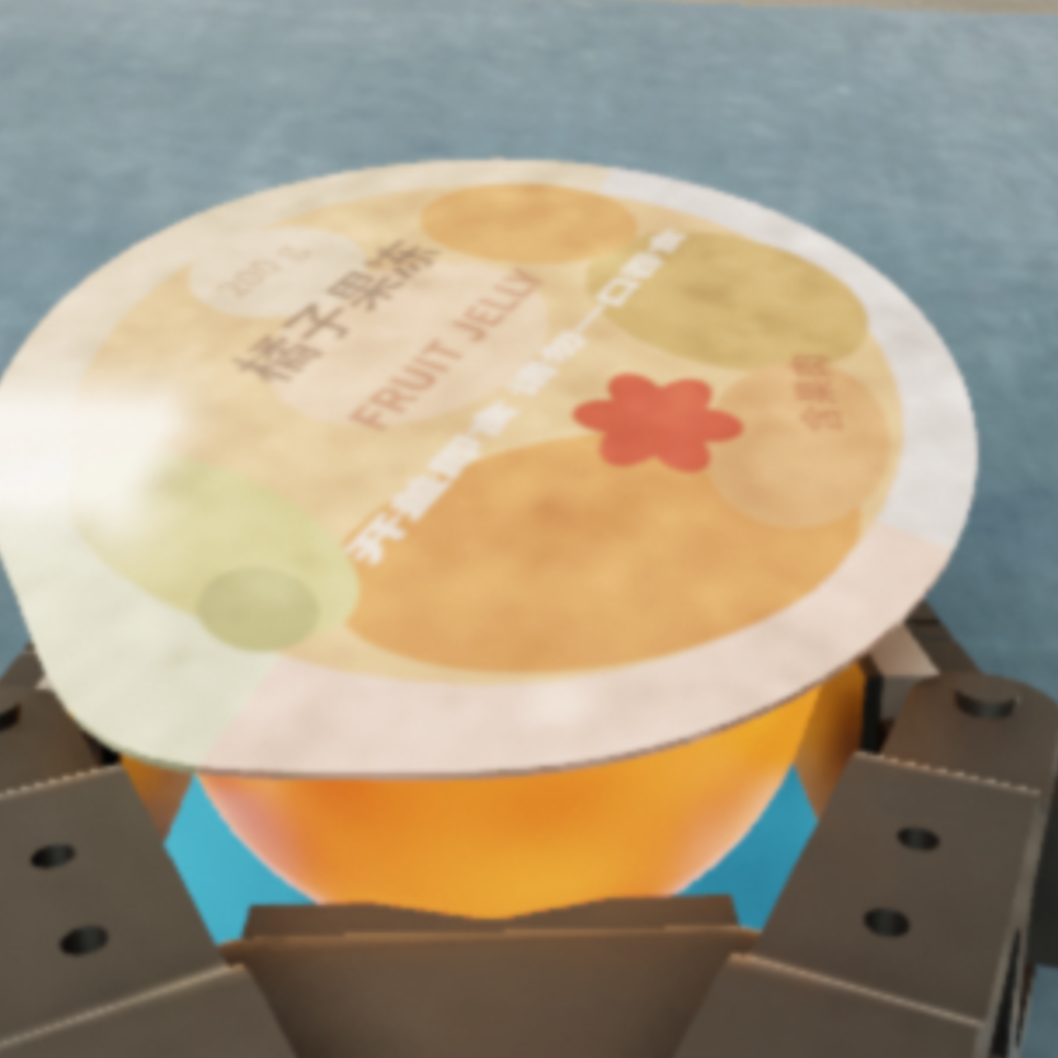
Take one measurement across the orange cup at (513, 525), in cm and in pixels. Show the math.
True size ≈ 8.4 cm
Endpoints: (137, 243), (800, 740)
Apparent size = √((800 - 137)² + (740 - 243)²) = 829 px
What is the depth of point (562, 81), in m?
0.52
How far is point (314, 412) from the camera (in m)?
0.12
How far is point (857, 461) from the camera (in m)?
0.12
